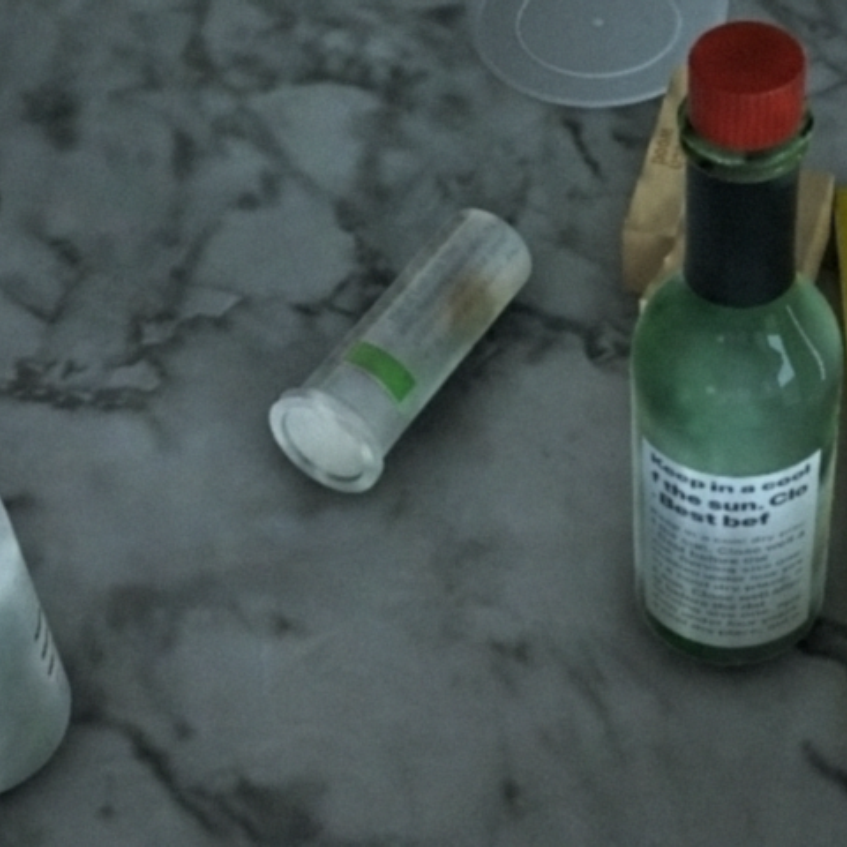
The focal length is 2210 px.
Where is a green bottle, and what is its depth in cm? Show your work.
Pixel: (772, 355)
Opposite edges: (631, 377), (841, 383)
Size in the image = √((841 − 631)² + (383 − 377)²) = 210 px
True size ≈ 4.7 cm
Distance = focal length × true size ÷ size in the image = 2210 × 4.7 ÷ 210 = 49.5 cm
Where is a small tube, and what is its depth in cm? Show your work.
Pixel: (482, 274)
Opposite edges: (395, 279), (474, 344)
Size in the image = √((474 − 395)² + (344 − 279)²) = 102 px
True size ≈ 2.9 cm
Distance = focal length × true size ÷ size in the image = 2210 × 2.9 ÷ 102 = 62.8 cm
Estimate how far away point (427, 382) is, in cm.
59.8
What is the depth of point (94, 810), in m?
0.536
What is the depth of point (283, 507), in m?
0.596
